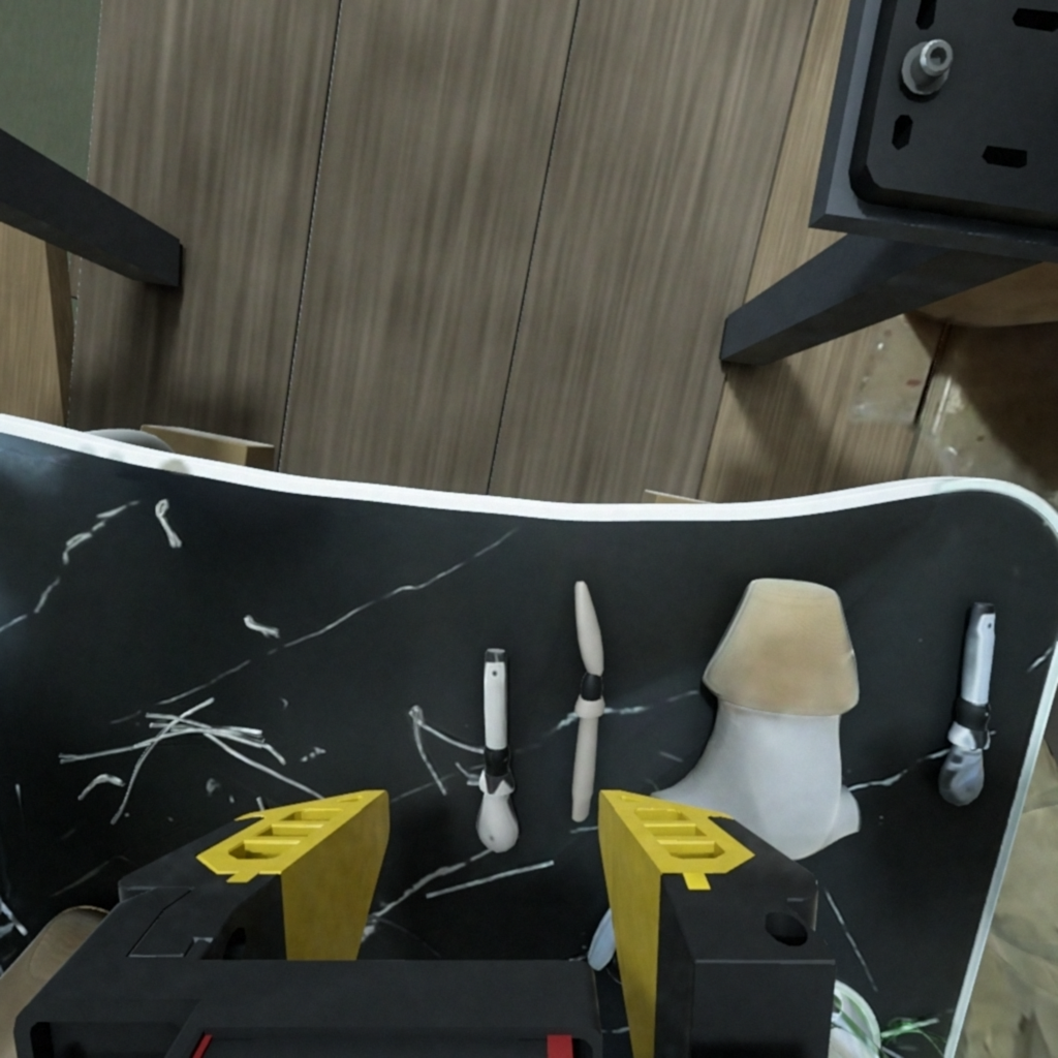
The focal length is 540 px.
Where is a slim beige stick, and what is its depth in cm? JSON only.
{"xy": [586, 701], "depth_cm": 21.0}
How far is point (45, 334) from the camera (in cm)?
58.9
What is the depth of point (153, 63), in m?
0.494
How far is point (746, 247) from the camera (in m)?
0.521
